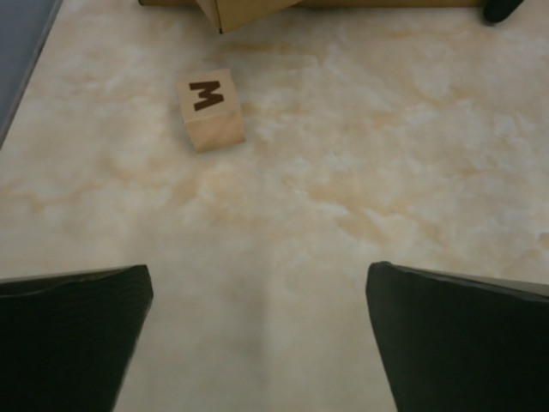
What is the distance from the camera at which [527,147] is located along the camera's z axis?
0.634ft

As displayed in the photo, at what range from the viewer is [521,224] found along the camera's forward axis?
6.91 inches

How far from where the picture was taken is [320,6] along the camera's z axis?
0.771 ft

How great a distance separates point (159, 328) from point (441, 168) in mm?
175

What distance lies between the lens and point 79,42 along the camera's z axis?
8.96 inches

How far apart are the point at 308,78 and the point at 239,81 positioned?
0.045 metres

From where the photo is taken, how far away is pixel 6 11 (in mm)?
274

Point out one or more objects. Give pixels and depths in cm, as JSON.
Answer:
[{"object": "wooden letter cube", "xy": [208, 112], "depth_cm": 16.6}]

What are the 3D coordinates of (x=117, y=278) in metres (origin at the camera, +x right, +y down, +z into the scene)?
(-0.035, 0.016, 0.073)

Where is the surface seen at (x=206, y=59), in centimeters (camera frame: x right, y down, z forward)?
(-4.6, -9.9, 22.1)

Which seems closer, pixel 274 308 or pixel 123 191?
pixel 274 308

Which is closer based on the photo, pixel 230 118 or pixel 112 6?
pixel 230 118

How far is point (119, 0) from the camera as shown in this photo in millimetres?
243

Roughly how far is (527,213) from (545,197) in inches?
0.60

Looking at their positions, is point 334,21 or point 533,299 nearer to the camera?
point 533,299

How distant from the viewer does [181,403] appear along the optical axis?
5.74 inches

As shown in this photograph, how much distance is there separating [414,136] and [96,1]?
24.8cm

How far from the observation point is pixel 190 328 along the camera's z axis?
6.20 inches
